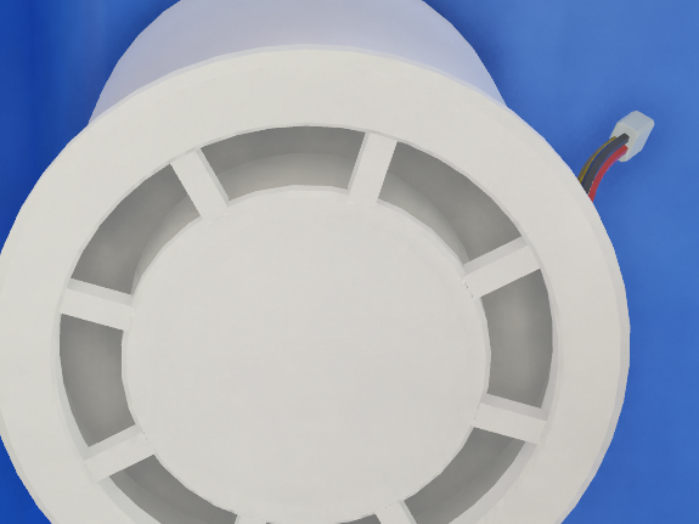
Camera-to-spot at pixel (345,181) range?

0.149 metres

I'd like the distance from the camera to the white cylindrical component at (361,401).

0.153 metres

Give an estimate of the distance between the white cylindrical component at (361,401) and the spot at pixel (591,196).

0.045 metres

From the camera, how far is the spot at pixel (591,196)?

0.186 metres

